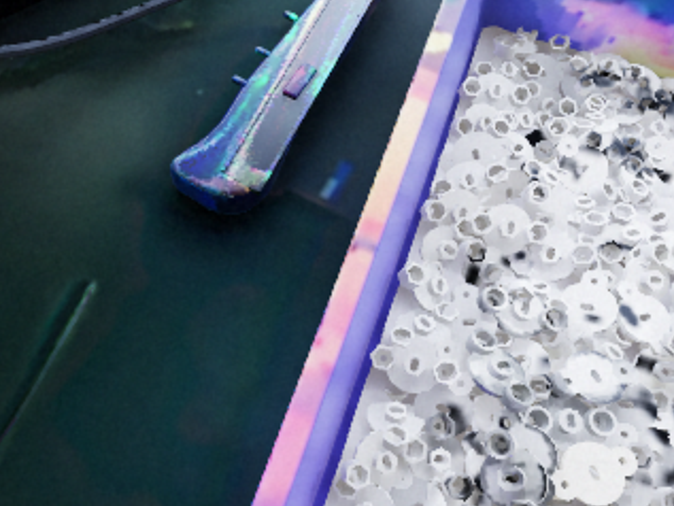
How far does the point at x=322, y=28 lie from the point of view of this shot?
=> 10.1 in
How far into the scene is the blue utility knife near x=222, y=183, counting from the camera?
=> 8.7 in
Compute the depth of the white disc near x=579, y=473 in camera coordinates.
=> 6.9 in
Estimate the camera's range to the point at x=443, y=481.
=> 6.8 in
If I drew a straight line from the white disc near x=579, y=473 to the blue utility knife near x=222, y=183, how long would it be?
=> 6.2 in
